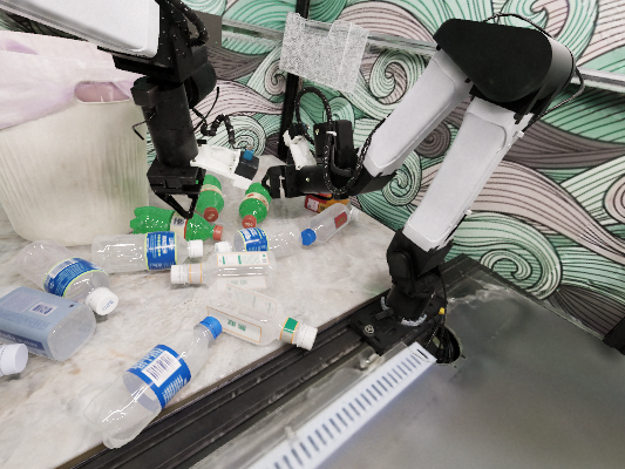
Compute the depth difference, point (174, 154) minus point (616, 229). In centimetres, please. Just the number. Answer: -13.1
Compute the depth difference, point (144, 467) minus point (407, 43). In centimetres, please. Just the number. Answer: -42.6
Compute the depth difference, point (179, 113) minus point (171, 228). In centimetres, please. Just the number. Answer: -16.3
